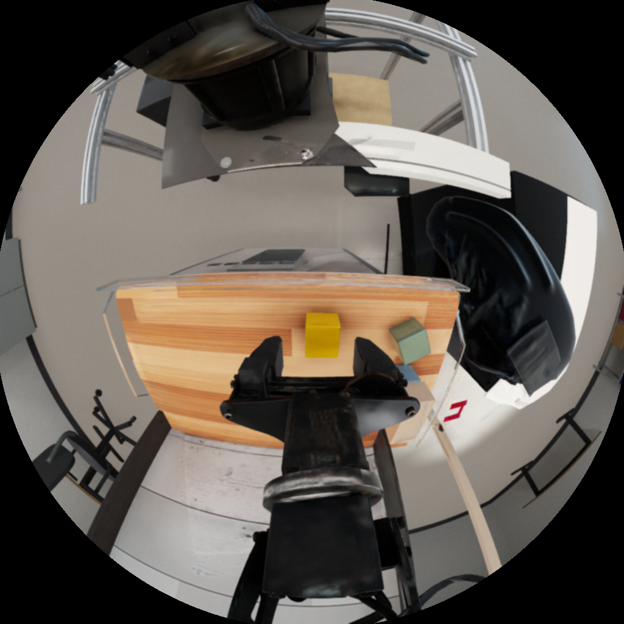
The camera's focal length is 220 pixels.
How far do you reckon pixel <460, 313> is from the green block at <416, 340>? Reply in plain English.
Straight line: 0.269 m.
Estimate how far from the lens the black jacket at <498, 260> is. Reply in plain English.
Looks like 0.222 m.
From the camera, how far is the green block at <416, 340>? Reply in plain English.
Estimated at 0.176 m.
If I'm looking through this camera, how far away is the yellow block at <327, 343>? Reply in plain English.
I'd estimate 0.178 m.
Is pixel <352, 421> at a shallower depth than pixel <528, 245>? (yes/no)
Yes.
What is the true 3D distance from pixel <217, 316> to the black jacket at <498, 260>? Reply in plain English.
Just about 0.363 m.
